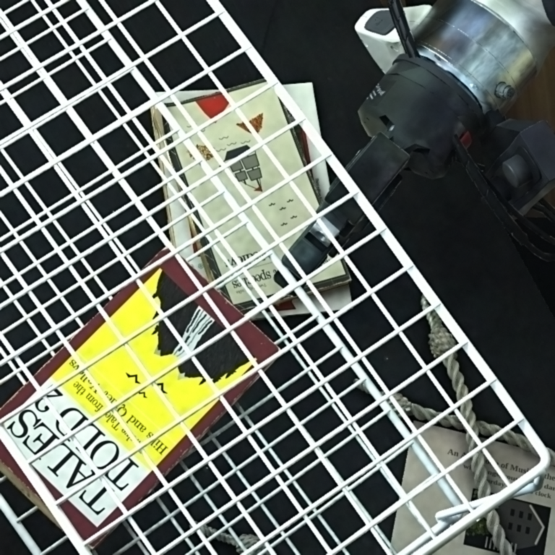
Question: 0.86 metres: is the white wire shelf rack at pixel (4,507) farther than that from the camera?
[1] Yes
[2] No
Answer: [1]

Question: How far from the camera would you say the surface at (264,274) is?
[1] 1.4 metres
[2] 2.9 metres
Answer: [1]

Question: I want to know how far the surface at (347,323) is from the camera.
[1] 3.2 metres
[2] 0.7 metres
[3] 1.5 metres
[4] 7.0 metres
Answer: [3]

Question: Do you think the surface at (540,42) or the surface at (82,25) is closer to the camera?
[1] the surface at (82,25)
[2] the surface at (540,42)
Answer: [2]

